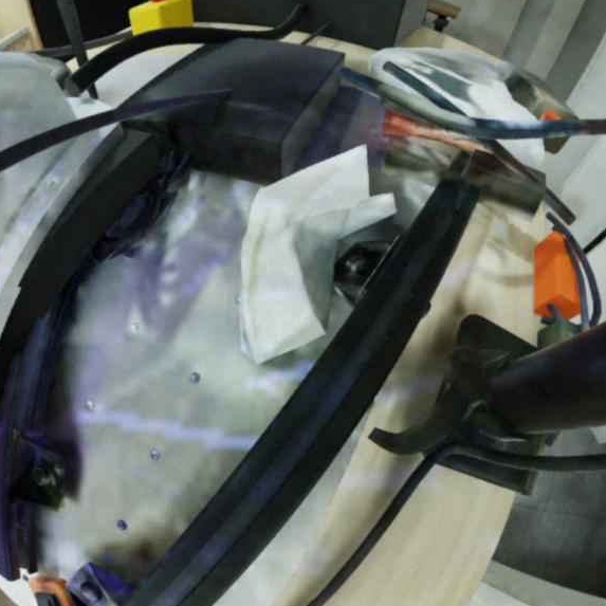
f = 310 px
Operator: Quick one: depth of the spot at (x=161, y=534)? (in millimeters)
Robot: 96
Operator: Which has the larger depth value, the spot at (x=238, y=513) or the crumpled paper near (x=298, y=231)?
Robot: crumpled paper near (x=298, y=231)
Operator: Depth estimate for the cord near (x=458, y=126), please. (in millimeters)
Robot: 91
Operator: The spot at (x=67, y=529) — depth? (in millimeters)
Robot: 88
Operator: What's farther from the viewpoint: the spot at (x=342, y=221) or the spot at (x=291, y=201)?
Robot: spot at (x=342, y=221)
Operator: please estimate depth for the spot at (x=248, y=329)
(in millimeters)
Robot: 119
